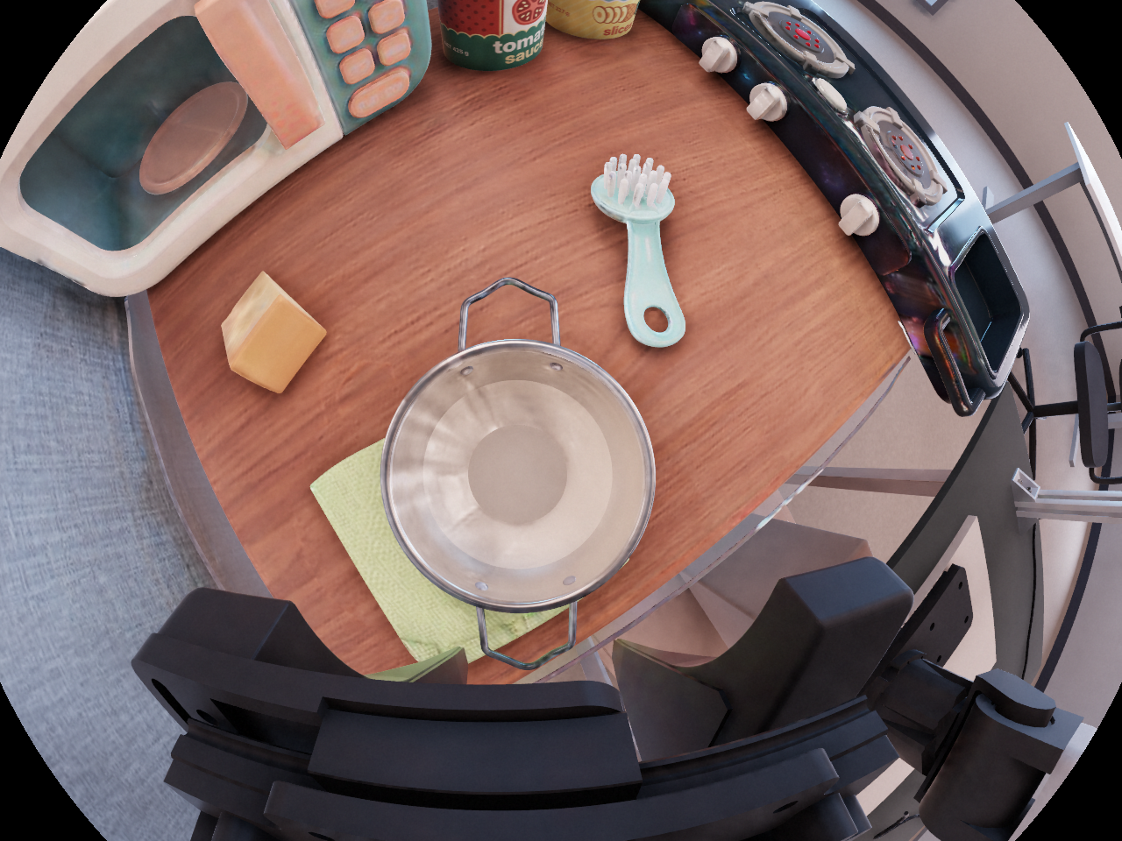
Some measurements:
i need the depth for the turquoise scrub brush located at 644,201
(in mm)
177 mm.

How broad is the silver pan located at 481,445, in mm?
98 mm.

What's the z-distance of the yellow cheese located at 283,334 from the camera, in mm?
153 mm.

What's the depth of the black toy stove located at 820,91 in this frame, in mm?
174 mm.

